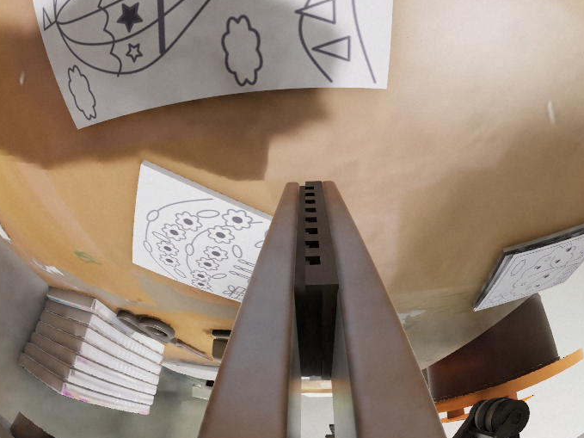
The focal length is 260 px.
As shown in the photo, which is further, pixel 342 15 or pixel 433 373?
pixel 433 373

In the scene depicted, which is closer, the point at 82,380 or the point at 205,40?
the point at 205,40

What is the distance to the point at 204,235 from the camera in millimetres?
126

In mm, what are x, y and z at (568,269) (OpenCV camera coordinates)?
(248, 47, 138)

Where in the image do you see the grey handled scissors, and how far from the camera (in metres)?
[156, 330], 0.278 metres

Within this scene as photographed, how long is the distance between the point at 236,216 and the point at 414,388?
0.344 feet

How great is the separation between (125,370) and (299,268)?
37.0 centimetres

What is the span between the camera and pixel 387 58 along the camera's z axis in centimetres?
6.1

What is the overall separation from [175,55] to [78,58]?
0.137 ft

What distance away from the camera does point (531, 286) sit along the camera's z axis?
0.156 m

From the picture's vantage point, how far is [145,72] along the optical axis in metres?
0.066

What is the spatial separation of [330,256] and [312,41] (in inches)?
2.32

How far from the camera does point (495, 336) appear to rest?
60.6cm

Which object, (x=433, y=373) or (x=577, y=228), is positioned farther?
(x=433, y=373)

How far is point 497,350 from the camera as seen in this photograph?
57.7 centimetres

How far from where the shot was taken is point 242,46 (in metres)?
0.062

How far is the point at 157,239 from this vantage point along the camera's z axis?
133mm

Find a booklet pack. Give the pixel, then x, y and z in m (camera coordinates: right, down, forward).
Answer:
(134, 384), at (-0.221, 0.228, 0.267)

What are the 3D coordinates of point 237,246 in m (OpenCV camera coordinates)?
(-0.028, 0.014, 0.132)
